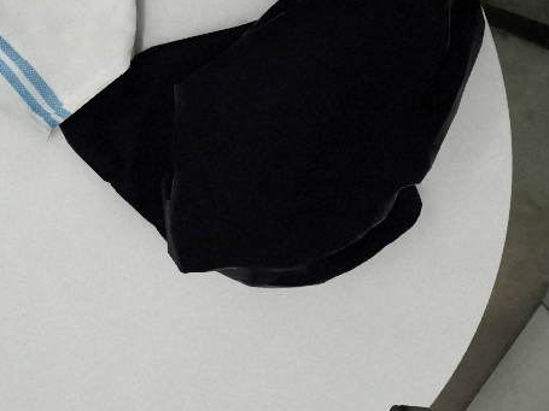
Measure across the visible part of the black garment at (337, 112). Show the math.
Actual size ≈ 30.6 cm
Opposite edges: (142, 216), (483, 35)
Size in the image = √((483 - 142)² + (216 - 35)²) = 386 px
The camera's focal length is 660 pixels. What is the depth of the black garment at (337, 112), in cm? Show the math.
Depth = focal length · actual size / size in the image = 660 · 30.6 / 386 = 52.3 cm
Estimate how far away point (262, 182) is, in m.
0.500
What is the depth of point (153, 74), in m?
0.539
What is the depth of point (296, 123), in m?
0.485
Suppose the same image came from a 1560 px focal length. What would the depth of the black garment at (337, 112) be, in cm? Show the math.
Depth = focal length · actual size / size in the image = 1560 · 30.6 / 386 = 123.7 cm
